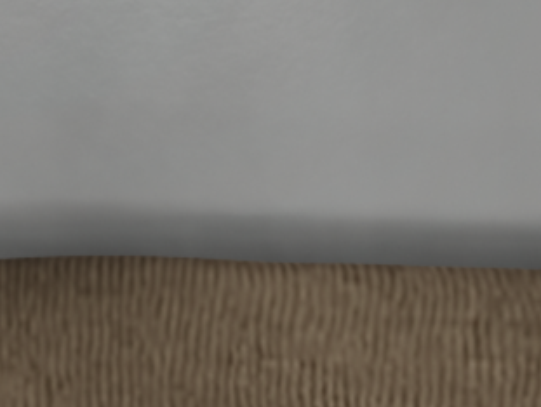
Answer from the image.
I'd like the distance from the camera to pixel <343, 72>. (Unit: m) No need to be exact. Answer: 0.24 m
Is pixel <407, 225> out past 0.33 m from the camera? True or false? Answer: false
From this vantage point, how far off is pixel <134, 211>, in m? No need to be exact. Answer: 0.24 m
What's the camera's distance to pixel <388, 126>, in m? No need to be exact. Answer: 0.24 m
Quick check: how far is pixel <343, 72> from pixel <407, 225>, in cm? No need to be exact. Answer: 3 cm
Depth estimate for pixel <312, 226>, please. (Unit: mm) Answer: 239 mm
